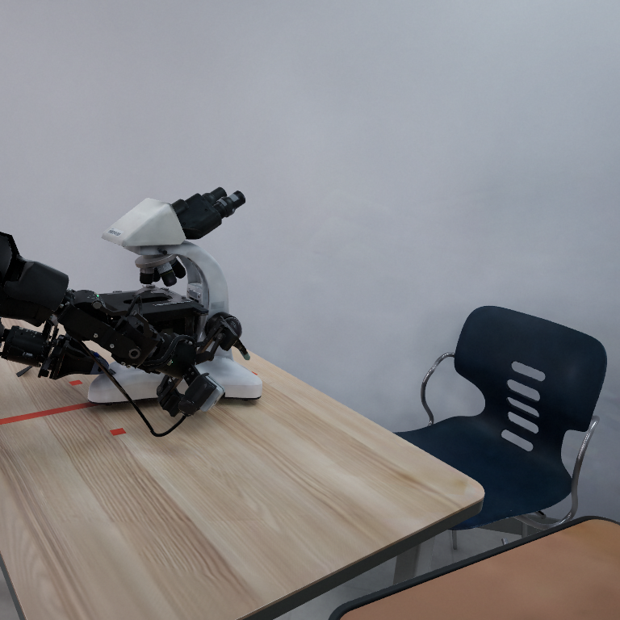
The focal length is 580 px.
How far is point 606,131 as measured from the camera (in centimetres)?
160.1

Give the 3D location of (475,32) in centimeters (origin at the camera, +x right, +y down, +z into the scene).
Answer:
(45.6, -76.6, 159.0)

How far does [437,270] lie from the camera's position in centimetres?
176.7

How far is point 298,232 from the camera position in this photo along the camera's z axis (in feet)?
5.917

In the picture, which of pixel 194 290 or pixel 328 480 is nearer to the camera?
pixel 328 480

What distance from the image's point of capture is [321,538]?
701mm

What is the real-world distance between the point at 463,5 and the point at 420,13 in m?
0.118

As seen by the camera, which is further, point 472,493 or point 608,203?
point 608,203

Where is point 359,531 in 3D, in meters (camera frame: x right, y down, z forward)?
(0.062, 0.278, 0.722)

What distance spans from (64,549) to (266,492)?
259 millimetres

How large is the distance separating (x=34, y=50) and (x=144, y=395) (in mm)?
1367

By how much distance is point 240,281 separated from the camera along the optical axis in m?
1.873

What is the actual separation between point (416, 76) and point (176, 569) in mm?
1458

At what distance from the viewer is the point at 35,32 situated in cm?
177.5

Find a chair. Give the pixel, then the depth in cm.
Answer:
[494, 331], 164.2 cm

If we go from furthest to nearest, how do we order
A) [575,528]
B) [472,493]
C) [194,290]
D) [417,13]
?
[417,13] > [194,290] > [472,493] > [575,528]

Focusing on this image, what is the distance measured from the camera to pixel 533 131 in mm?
1629

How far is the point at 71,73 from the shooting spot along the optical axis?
1.790 meters
